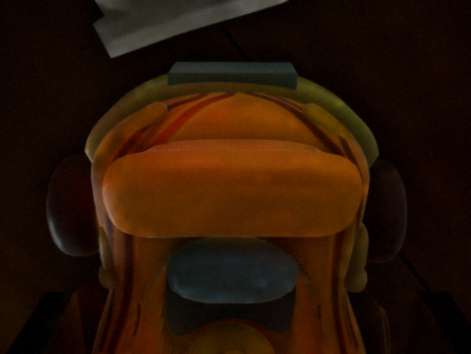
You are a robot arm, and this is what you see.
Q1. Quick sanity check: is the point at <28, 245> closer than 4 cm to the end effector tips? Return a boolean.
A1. false

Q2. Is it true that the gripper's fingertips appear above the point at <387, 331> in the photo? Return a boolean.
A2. true

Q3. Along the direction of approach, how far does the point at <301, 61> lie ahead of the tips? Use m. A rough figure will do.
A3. 0.03 m

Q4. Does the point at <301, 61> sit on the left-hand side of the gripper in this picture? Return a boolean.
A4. false

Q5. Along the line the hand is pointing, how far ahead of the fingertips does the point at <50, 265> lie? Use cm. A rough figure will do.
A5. 3 cm

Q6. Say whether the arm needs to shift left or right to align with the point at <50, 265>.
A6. left

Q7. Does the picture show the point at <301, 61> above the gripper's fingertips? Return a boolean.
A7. true

